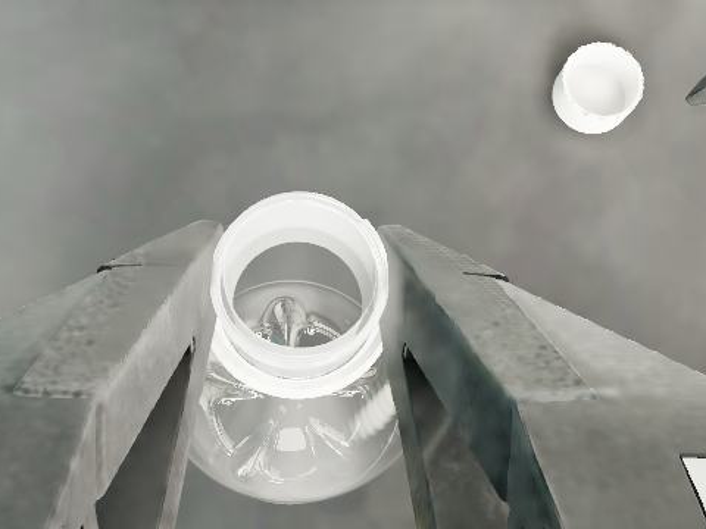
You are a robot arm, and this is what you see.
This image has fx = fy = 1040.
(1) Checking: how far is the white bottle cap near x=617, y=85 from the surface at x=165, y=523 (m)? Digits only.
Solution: 0.321
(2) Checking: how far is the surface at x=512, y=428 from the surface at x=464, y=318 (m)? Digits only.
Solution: 0.025
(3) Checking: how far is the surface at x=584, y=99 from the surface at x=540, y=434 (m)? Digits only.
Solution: 0.333
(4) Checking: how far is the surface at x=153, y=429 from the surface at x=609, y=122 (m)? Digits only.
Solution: 0.292
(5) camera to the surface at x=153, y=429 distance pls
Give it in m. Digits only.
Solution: 0.134
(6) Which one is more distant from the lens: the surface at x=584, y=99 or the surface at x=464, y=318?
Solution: surface at x=584, y=99
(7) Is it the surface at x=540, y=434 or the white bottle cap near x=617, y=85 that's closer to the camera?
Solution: surface at x=540, y=434
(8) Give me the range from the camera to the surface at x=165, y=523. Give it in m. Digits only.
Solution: 0.128
